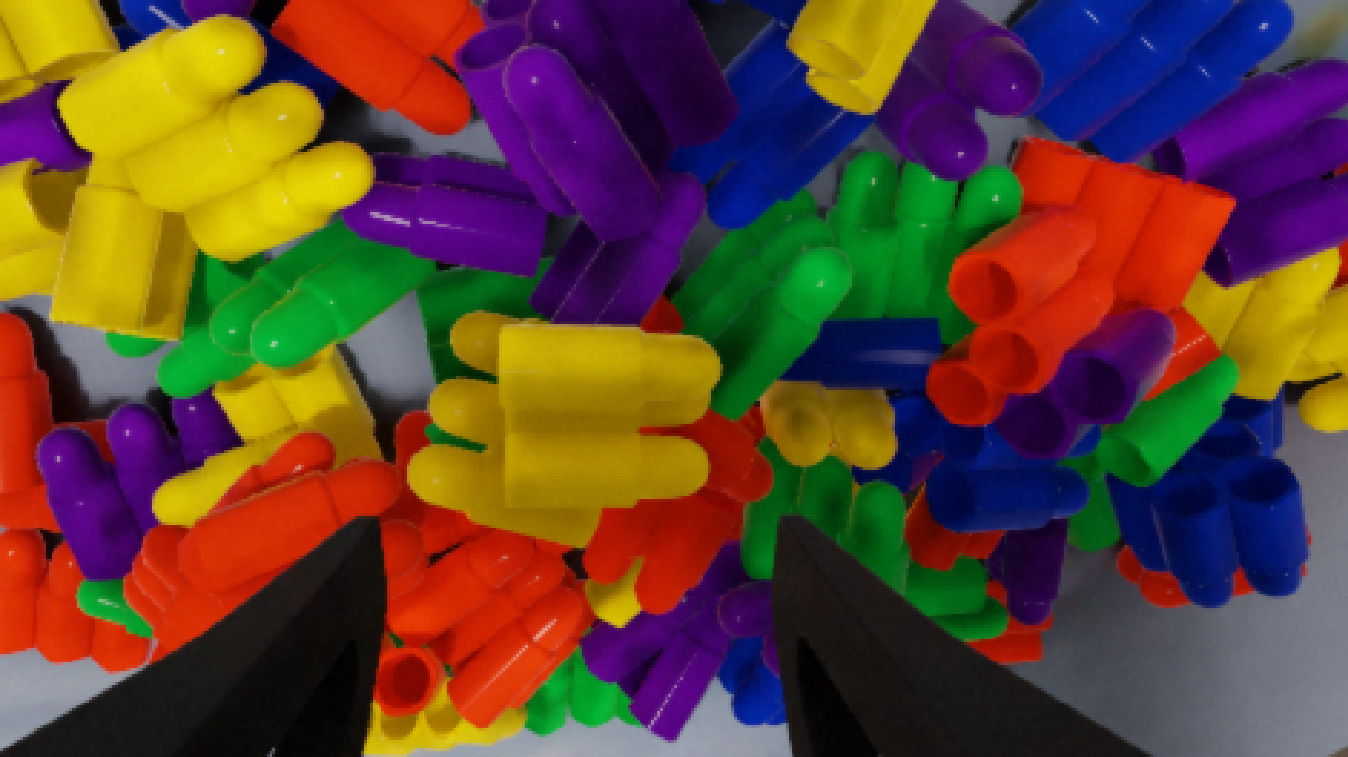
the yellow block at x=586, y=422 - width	1.4 inches
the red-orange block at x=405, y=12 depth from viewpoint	6.3 inches
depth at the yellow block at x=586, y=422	6.6 inches
